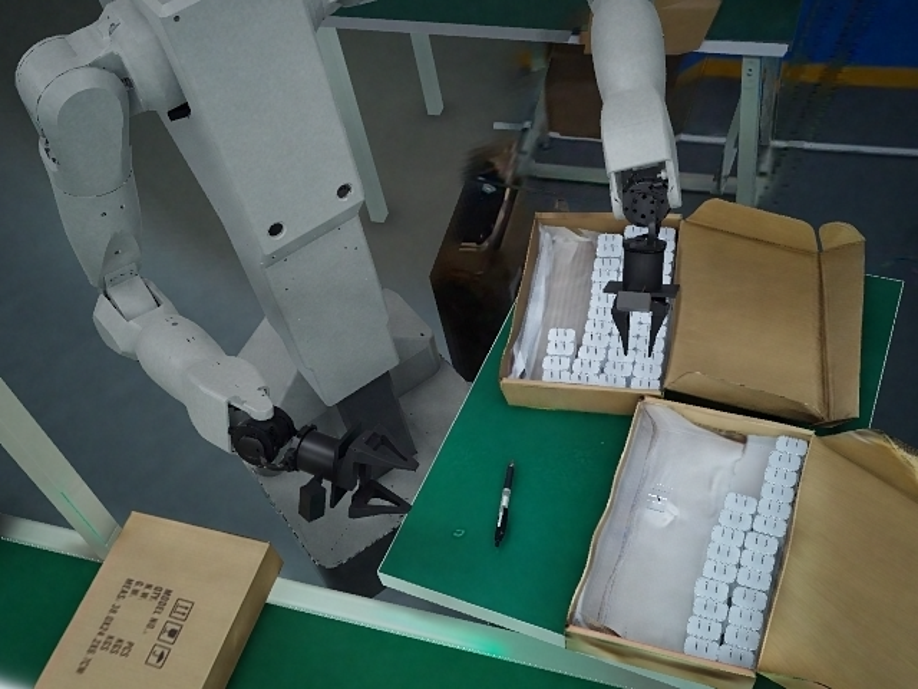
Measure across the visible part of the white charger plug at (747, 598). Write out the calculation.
True size ≈ 4.2 cm
Endpoints: (733, 594), (765, 604)
Apparent size = √((765 - 733)² + (604 - 594)²) = 34 px
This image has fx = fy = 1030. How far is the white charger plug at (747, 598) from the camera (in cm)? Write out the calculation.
Distance = focal length · true size / apparent size = 1030 · 4.2 / 34 = 127.2 cm
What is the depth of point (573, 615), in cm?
135.9
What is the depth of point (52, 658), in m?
1.49
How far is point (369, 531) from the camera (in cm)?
212.1
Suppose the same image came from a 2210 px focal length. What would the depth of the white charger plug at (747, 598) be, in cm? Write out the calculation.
Distance = focal length · true size / apparent size = 2210 · 4.2 / 34 = 273.0 cm
